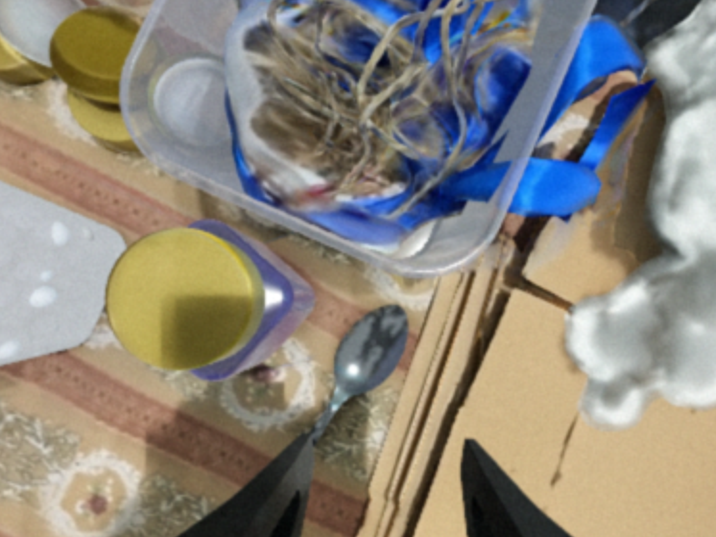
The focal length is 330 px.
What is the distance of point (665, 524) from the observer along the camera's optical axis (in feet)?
0.573

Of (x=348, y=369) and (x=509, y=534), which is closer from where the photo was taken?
(x=509, y=534)

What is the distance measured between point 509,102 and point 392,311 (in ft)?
0.430

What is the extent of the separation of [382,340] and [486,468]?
141 mm

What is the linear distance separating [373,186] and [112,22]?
0.577 feet

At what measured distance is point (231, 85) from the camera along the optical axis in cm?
17.3

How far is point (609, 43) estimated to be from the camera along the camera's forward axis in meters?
0.128

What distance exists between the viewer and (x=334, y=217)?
0.601ft

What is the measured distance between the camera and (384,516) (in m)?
0.198

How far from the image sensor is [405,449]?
203mm

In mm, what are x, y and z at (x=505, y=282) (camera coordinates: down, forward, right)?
(11, 206, 99)

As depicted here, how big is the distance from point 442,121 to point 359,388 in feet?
0.530

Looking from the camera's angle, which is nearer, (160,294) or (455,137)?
(160,294)

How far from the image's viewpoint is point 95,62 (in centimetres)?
21.8

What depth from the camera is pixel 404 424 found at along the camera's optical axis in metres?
0.206

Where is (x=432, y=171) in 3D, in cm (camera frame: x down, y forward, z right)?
(-4.8, 17.0, 4.0)

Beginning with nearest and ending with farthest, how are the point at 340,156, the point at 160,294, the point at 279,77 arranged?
the point at 160,294
the point at 279,77
the point at 340,156
